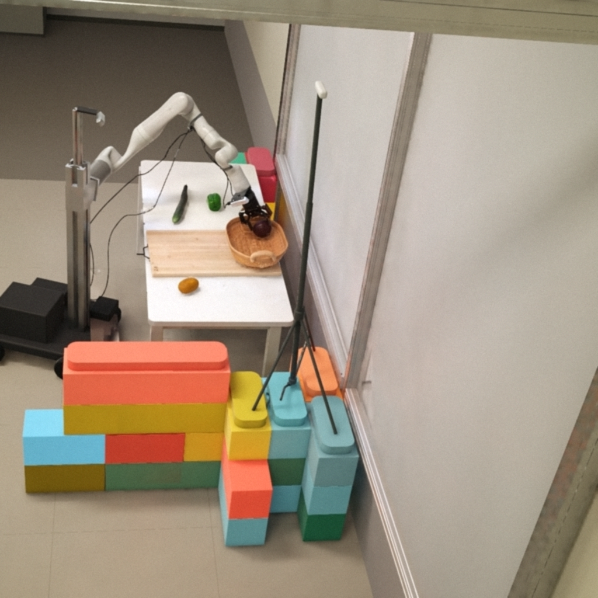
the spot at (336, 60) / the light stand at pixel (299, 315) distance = 128 cm
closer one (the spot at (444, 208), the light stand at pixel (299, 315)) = the spot at (444, 208)
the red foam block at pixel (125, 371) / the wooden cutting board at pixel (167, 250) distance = 91 cm
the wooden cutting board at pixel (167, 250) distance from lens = 423 cm
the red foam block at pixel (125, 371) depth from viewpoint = 346 cm
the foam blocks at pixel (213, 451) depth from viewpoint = 375 cm
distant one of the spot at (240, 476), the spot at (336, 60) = the spot at (336, 60)
